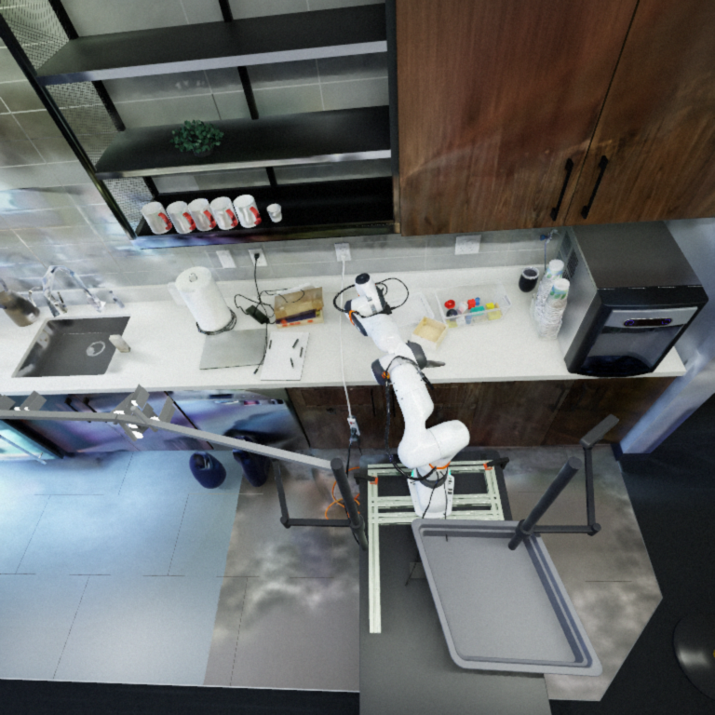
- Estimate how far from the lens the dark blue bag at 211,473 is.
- 2.51 meters.
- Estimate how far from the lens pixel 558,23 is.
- 1.13 meters.
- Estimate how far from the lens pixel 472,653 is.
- 1.42 meters.
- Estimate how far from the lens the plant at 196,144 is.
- 1.46 meters.
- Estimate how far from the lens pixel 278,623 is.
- 2.24 meters.
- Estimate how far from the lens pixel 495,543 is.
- 1.61 meters.
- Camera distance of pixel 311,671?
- 2.11 meters.
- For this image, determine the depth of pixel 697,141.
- 1.37 meters.
